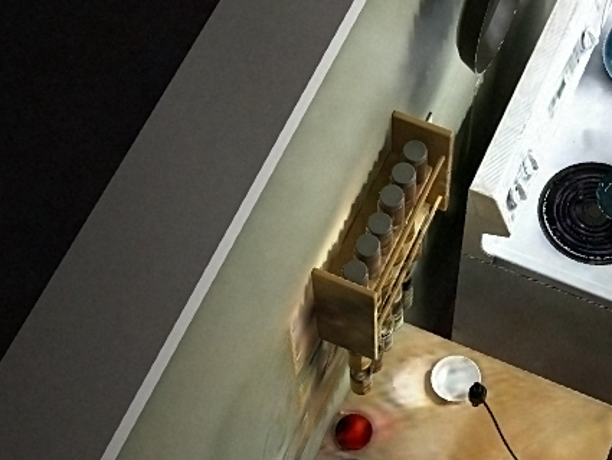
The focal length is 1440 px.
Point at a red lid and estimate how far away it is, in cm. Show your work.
Position in the image: (356, 439)
Edge pixels: (335, 431), (372, 431)
Apparent size = 372 - 335 = 37 px
Physical size ≈ 7.2 cm
Distance from the camera = focal length * physical size / apparent size = 1440 * 7.2 / 37 = 280.2 cm
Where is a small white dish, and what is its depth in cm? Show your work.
Position in the image: (448, 381)
Edge pixels: (439, 396), (469, 359)
Apparent size = sqrt((469 - 439)^2 + (396 - 359)^2) = 48 px
Physical size ≈ 9.9 cm
Distance from the camera = focal length * physical size / apparent size = 1440 * 9.9 / 48 = 297.0 cm
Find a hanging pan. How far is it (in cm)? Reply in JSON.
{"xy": [490, 25], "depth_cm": 241.6}
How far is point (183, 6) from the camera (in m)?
4.377
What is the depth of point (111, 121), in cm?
418.0
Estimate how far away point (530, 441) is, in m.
2.830
